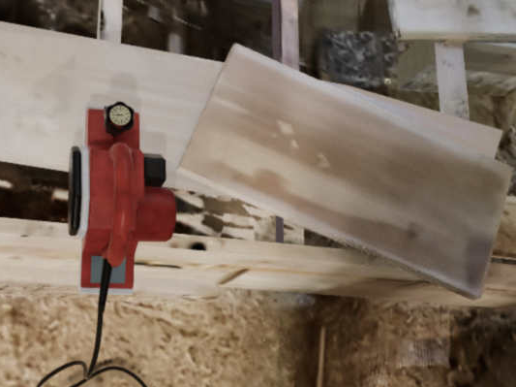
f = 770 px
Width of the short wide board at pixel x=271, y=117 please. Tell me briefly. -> Looks like 23.1 cm.
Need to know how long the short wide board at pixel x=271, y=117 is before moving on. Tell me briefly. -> Around 51.0 cm long.
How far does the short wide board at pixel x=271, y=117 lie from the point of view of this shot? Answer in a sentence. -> The camera is 118.2 cm from the short wide board at pixel x=271, y=117.
